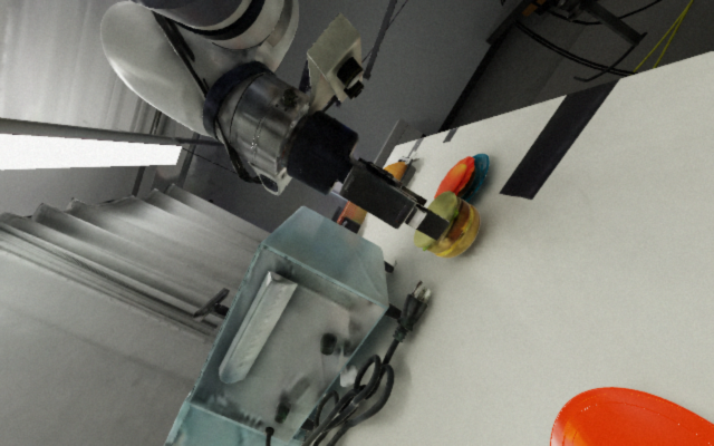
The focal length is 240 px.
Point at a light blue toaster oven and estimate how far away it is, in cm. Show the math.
Location: (315, 335)
Edge pixels: (224, 321), (339, 375)
Apparent span = sqrt((339 - 224)^2 + (375 - 321)^2) = 127 px
Actual span: about 17.3 cm
Distance from the camera = focal length * actual span / apparent span = 240 * 17.3 / 127 = 32.7 cm
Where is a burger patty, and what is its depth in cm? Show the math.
Location: (457, 224)
Edge pixels: (438, 252), (466, 202)
Apparent span = sqrt((466 - 438)^2 + (252 - 202)^2) = 57 px
Actual span: about 5.9 cm
Distance from the camera = focal length * actual span / apparent span = 240 * 5.9 / 57 = 24.8 cm
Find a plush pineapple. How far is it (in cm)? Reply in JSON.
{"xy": [398, 170], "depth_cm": 63.3}
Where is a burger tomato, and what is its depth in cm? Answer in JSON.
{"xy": [461, 175], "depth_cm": 30.3}
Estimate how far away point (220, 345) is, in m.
0.323
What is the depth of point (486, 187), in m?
0.283
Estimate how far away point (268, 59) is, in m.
0.233
